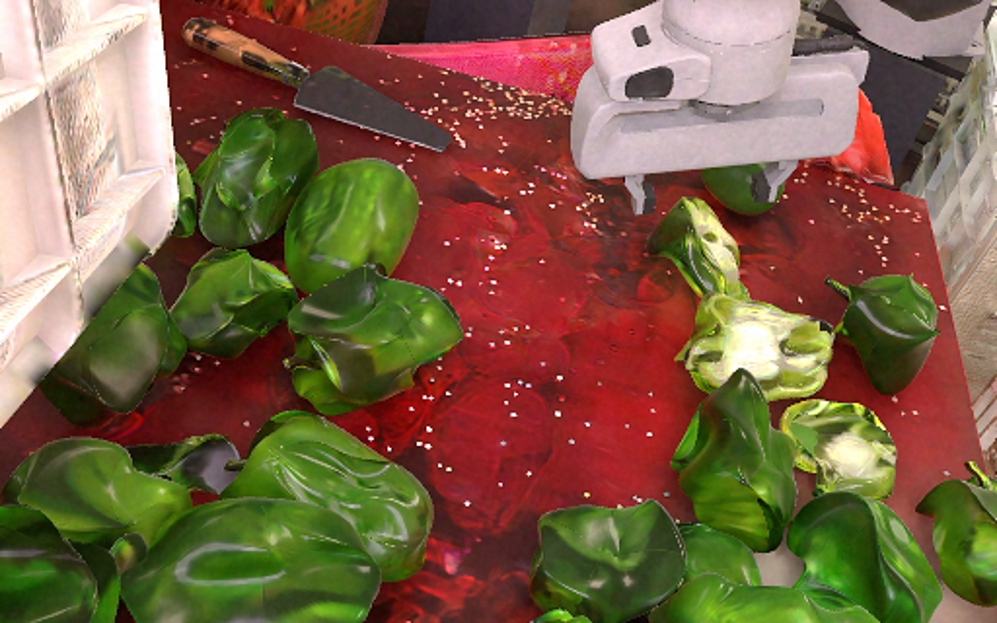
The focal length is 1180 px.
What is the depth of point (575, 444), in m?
0.782
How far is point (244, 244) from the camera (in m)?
0.834
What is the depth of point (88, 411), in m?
0.671
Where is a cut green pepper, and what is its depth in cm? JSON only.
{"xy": [717, 263], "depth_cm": 87.5}
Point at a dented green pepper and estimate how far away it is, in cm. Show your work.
Position in the image: (382, 329)
Edges: (292, 374), (445, 297)
Size in the image = √((445 - 292)² + (374 - 297)²) = 171 px
Physical size ≈ 11.1 cm
Distance from the camera = focal length · physical size / size in the image = 1180 · 11.1 / 171 = 76.6 cm
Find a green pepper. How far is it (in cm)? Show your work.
Position in the image: (279, 154)
Edges: (212, 241), (287, 119)
Size in the image = √((287 - 212)² + (241 - 119)²) = 143 px
Physical size ≈ 10.3 cm
Distance from the camera = focal length · physical size / size in the image = 1180 · 10.3 / 143 = 85.0 cm
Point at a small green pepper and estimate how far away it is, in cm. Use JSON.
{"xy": [230, 310], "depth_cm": 74.5}
